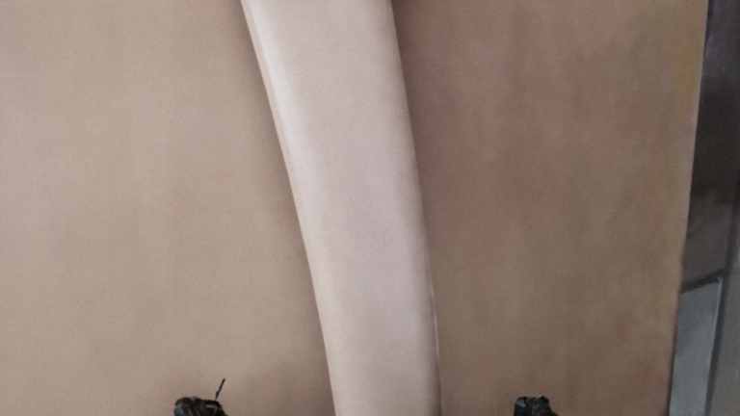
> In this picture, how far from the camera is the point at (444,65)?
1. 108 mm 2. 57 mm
1.
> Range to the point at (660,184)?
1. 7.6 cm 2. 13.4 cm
2.
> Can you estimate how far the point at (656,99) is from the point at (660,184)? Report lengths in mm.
14 mm.
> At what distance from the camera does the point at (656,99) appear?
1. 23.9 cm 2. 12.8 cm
2.
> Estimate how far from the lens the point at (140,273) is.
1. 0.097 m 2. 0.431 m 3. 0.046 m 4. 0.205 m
1.
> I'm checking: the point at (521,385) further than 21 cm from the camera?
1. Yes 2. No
2.
